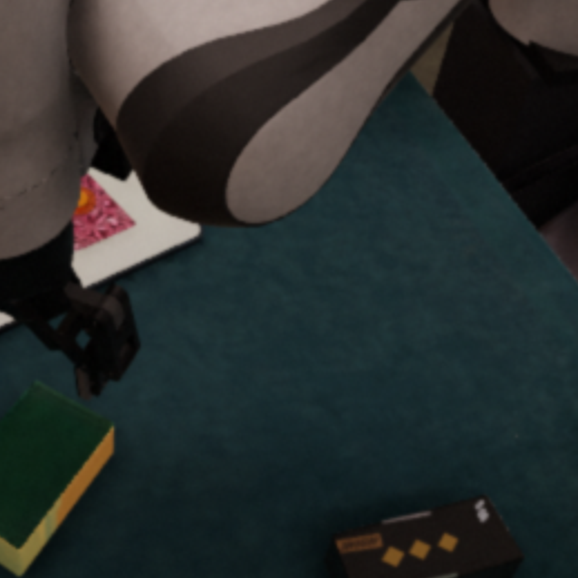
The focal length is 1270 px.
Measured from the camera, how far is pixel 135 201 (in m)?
0.979

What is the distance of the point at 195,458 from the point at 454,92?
622 mm

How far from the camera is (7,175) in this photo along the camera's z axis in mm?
559

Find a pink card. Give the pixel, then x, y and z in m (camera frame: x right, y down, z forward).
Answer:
[99,226], at (-0.143, -0.047, 0.952)

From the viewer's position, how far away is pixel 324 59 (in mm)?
495

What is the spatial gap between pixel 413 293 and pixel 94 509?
12.25 inches

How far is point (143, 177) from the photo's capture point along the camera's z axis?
51.4 centimetres

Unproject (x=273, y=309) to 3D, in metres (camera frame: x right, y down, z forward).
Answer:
(-0.012, 0.015, 0.933)

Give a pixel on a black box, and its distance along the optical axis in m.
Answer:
(425, 572), 0.756 m

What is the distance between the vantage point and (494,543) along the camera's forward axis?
77.9cm

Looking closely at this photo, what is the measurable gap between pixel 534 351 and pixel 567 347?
2.7cm

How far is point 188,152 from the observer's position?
0.496 m

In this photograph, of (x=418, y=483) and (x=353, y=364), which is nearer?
(x=418, y=483)

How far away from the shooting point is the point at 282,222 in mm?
999

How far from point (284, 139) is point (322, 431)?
1.296 feet

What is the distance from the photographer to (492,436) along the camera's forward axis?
2.895 feet

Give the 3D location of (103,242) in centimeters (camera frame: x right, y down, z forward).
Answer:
(-13.8, -3.5, 94.4)
